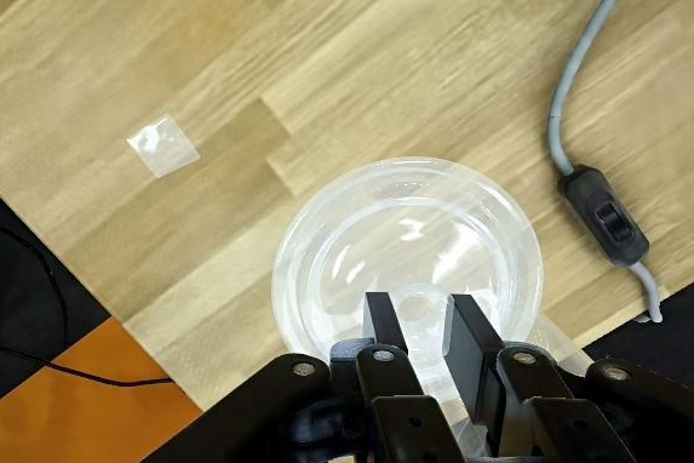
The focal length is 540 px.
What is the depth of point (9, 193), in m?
0.297
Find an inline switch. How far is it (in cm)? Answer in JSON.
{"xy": [597, 218], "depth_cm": 28.1}
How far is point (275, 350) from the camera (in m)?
0.328
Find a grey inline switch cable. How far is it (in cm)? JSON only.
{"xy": [649, 287], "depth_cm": 30.9}
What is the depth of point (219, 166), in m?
0.293
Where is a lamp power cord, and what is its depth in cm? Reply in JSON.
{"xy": [590, 29], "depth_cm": 25.4}
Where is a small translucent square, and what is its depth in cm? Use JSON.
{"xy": [159, 147], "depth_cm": 28.7}
